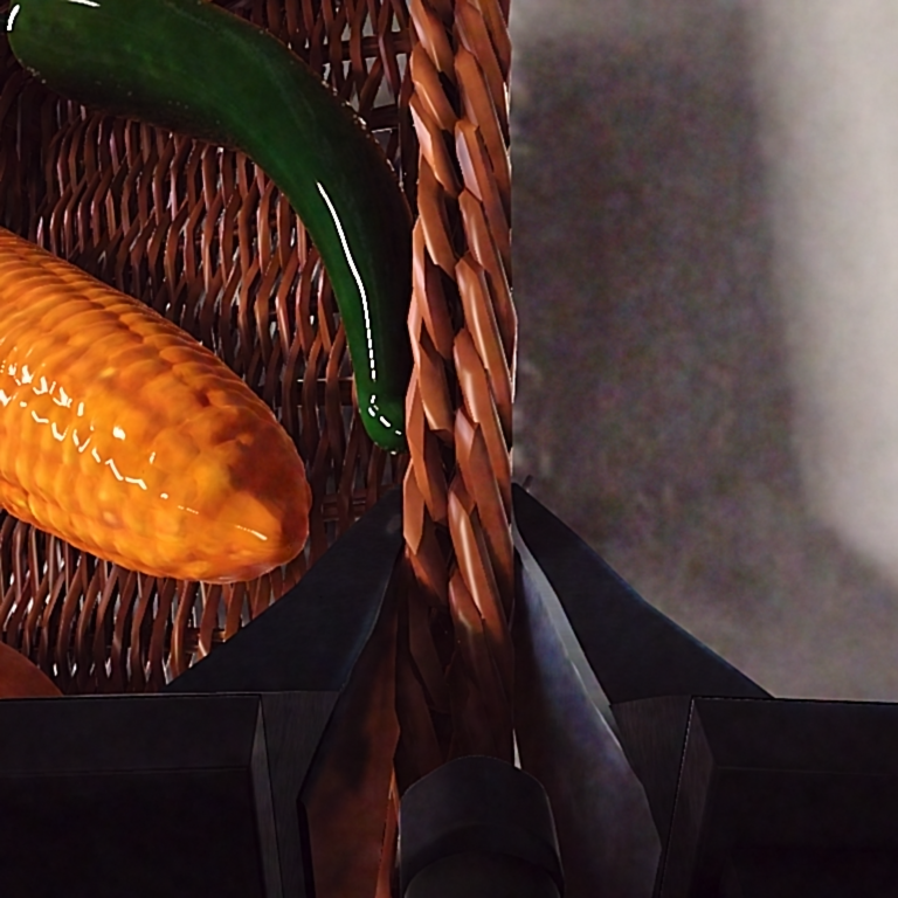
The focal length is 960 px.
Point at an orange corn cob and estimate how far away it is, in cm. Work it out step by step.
Location: (97, 372)
Edges: (67, 541), (183, 329)
Size in the image = sqrt((183 - 67)**2 + (541 - 329)**2) = 242 px
Real size ~ 4.1 cm
Depth = focal length * real size / size in the image = 960 * 4.1 / 242 = 16.3 cm
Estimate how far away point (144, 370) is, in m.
0.152
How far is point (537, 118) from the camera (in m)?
0.217
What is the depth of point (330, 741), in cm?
7.6
